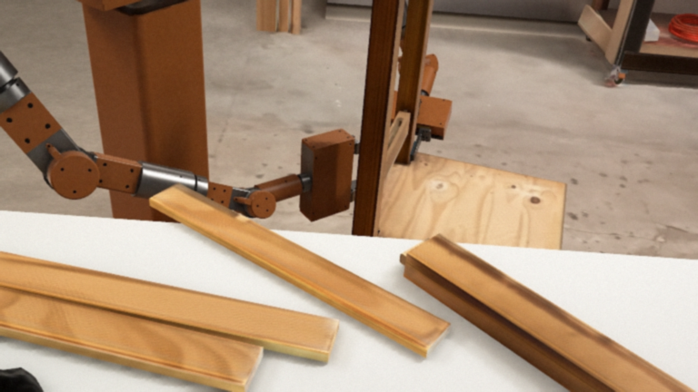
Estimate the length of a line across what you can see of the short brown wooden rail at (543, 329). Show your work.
Real size: about 5.3 cm
Edges: (525, 360), (558, 306)
Size in the image = sqrt((558 - 525)^2 + (360 - 306)^2) = 63 px
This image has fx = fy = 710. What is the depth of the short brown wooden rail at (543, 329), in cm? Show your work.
Distance from the camera = focal length * real size / size in the image = 710 * 5.3 / 63 = 59.7 cm
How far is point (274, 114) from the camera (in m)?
2.688
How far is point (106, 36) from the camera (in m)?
1.116
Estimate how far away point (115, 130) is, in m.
1.215
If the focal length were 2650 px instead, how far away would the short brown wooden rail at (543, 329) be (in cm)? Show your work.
Distance from the camera = focal length * real size / size in the image = 2650 * 5.3 / 63 = 222.9 cm
